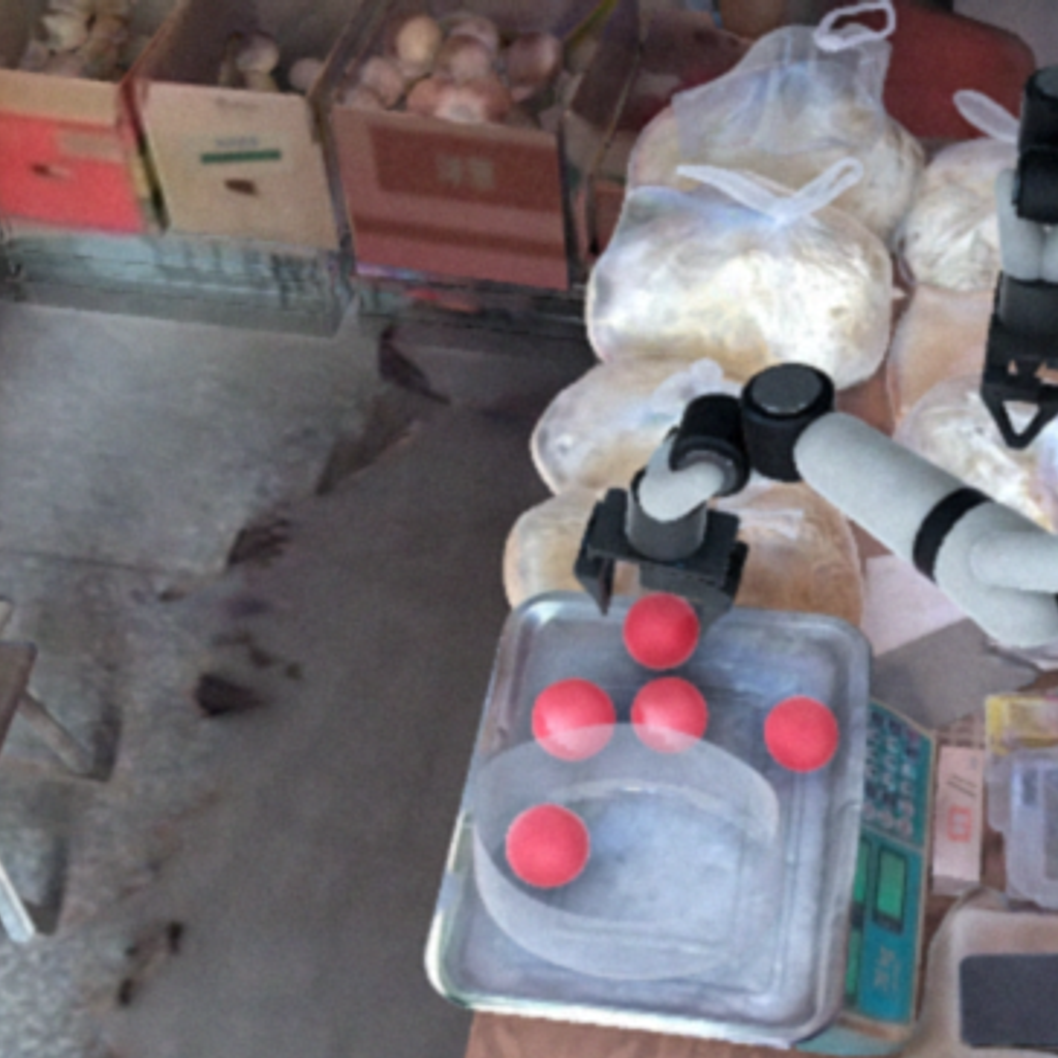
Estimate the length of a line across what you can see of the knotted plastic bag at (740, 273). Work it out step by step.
Actual span ≈ 28.8 cm
Edges: (590, 273), (891, 273)
Span in pixels = 891 - 590 = 301 px
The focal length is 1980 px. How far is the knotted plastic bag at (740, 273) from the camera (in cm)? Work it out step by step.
Distance = focal length * actual span / span in pixels = 1980 * 28.8 / 301 = 189.4 cm
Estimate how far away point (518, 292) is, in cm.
303.0
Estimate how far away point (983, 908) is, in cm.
147.8
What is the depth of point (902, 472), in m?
1.247
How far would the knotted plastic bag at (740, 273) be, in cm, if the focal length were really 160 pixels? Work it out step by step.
Distance = focal length * actual span / span in pixels = 160 * 28.8 / 301 = 15.3 cm
